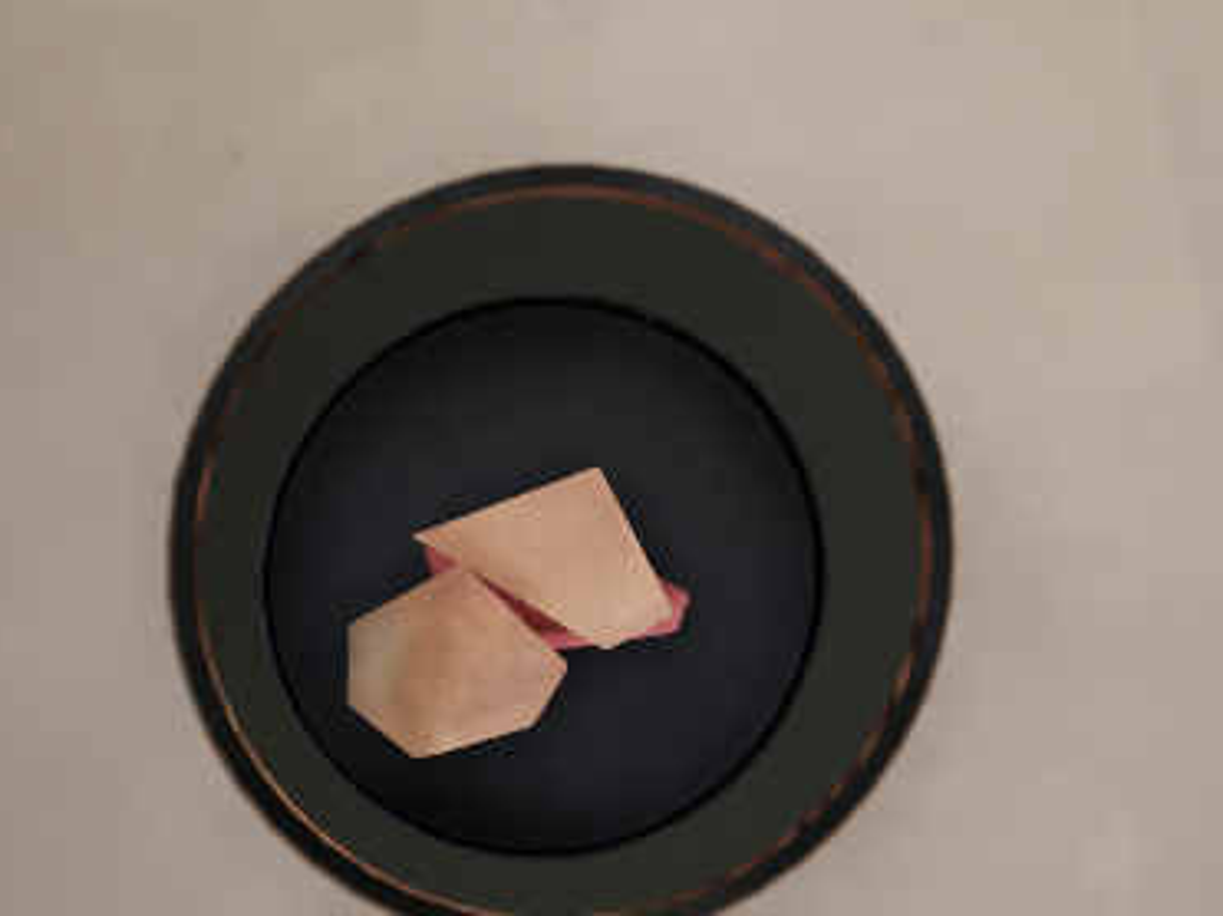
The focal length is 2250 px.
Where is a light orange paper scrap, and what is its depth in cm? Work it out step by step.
Position in the image: (436, 663)
Edge pixels: (381, 606), (507, 732)
Apparent span = √((507 − 381)² + (732 − 606)²) = 178 px
True span ≈ 2.5 cm
Depth = focal length × true span ÷ apparent span = 2250 × 2.5 ÷ 178 = 31.6 cm
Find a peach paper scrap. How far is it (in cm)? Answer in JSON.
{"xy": [601, 584], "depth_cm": 31.4}
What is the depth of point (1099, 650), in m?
0.334
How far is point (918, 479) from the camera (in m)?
0.239
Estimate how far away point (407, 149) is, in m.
0.329
